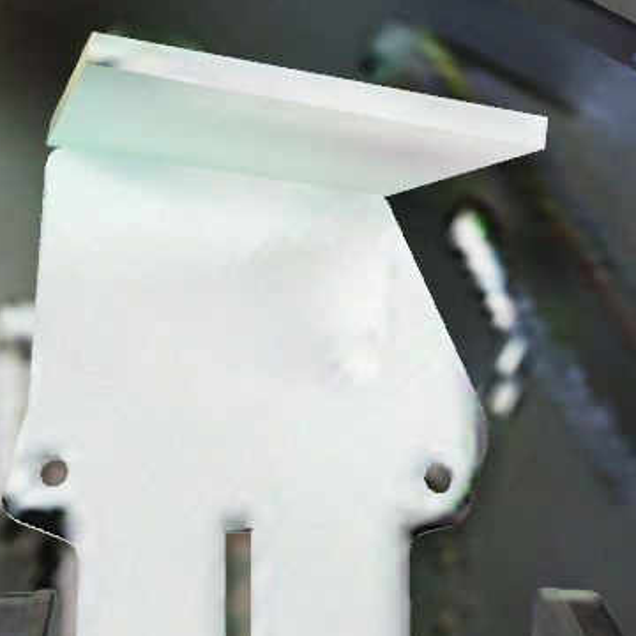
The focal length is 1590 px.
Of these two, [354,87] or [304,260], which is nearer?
[354,87]

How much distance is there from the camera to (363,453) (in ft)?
0.686

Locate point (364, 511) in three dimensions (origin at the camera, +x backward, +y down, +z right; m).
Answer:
(-0.208, 0.025, 0.006)

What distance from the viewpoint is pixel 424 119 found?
0.189 meters

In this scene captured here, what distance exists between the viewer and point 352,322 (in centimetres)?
21.3

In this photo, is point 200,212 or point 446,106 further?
point 200,212

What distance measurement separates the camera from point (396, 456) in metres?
0.209

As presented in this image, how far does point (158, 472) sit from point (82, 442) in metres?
0.011

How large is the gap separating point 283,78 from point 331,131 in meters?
0.011

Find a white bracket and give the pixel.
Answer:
(219,325)

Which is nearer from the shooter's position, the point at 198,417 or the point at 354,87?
the point at 354,87

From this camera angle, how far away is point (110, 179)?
8.48 inches

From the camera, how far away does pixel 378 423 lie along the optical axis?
8.28 inches

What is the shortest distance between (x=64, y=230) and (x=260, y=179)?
2.8cm

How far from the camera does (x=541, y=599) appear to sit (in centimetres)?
15.9

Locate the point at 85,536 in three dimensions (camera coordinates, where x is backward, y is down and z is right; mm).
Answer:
(-205, 28, -30)

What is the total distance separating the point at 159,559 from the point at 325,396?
3.0 centimetres

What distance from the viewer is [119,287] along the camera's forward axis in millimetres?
212
